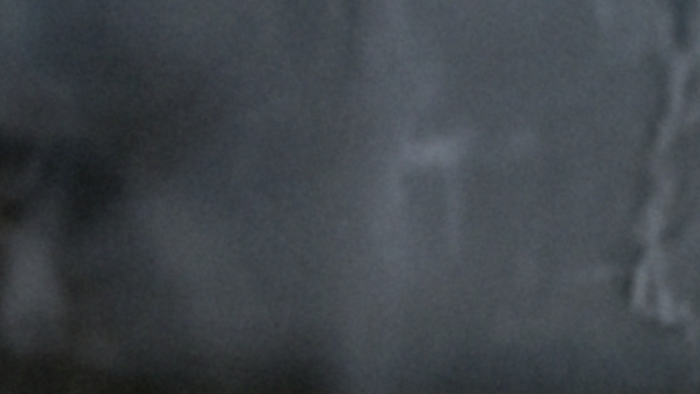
From where this photo was taken, how far away is point (x=99, y=109)? I need it in meters. Return JSON.
Answer:
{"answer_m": 0.148}
Is point (x=35, y=255) out past 0.07 m from the camera? Return JSON.
Answer:
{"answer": true}
From this vantage point, how far off is point (x=60, y=56)? I need it in meters. Return JSON.
Answer:
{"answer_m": 0.146}
How far does point (x=413, y=156) lie from the point of view of this shot? I need it in meters. Return JSON.
Answer:
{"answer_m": 0.149}
